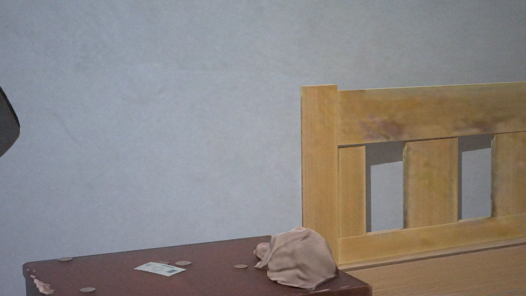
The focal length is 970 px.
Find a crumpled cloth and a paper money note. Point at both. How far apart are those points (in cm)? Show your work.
Crumpled cloth: at (309, 264), depth ~ 130.4 cm
Paper money note: at (169, 269), depth ~ 137.4 cm
Offset across the image ~ 19.5 cm
Depth offset = 137.4 - 130.4 = 7.0 cm
Total distance = sqrt(offset across the image**2 + depth offset**2) = sqrt(19.5**2 + 7.0**2) = 20.7 cm
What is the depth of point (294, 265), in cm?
130.5
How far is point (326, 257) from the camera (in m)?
1.319
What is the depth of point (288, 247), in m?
1.321
